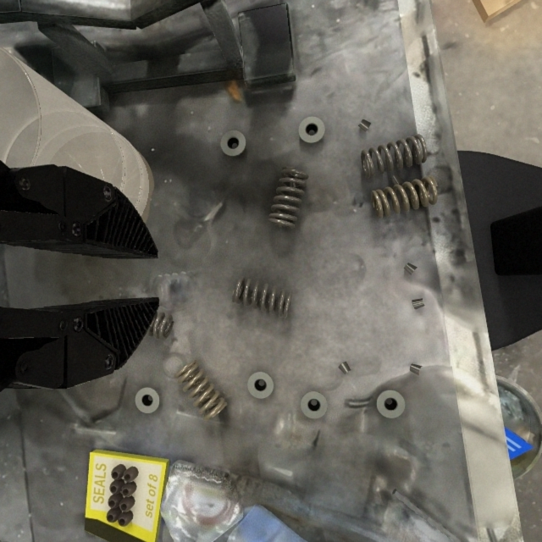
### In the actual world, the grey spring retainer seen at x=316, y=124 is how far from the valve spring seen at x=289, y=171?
2.2 inches.

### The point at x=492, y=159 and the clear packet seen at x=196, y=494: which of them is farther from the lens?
The point at x=492, y=159.

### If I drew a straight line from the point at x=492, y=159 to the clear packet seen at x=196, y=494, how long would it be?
42.6 inches.

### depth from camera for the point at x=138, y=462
14.3 inches.

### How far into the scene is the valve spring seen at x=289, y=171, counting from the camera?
13.2 inches.

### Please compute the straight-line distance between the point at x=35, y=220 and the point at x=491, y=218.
44.7 inches.

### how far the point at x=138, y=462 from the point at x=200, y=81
15.0 inches.

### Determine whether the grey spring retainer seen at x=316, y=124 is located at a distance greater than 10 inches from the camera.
Yes.

